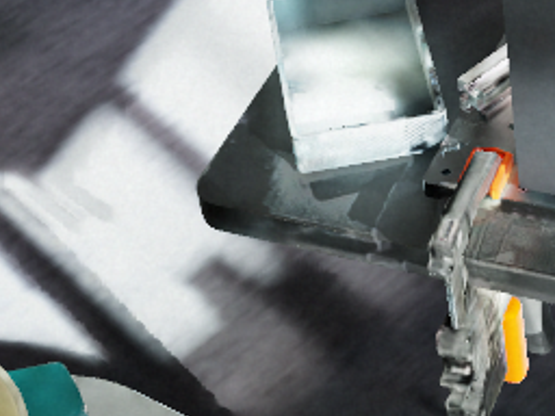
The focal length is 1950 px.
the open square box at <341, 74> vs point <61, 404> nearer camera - Point <61, 404>
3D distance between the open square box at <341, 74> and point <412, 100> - 0.06 m
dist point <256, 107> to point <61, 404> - 0.65 m
